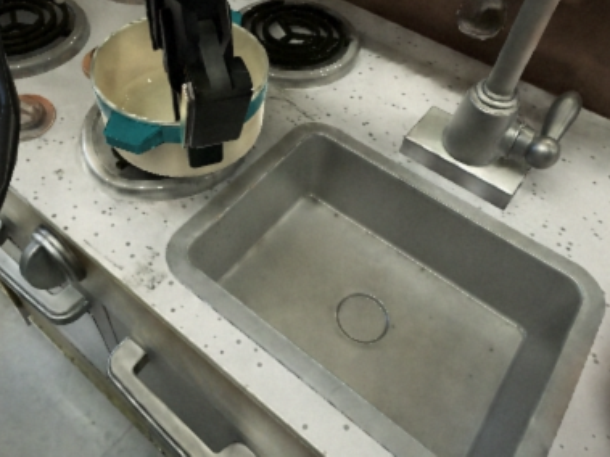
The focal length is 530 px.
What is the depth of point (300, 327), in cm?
40.2
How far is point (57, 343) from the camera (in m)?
0.858
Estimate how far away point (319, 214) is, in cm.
47.1
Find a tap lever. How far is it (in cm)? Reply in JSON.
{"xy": [536, 158], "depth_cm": 37.5}
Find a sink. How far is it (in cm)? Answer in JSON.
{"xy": [453, 358], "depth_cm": 39.3}
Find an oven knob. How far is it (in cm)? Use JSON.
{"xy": [45, 275], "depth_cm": 40.9}
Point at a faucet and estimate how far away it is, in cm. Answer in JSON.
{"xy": [490, 134], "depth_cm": 37.9}
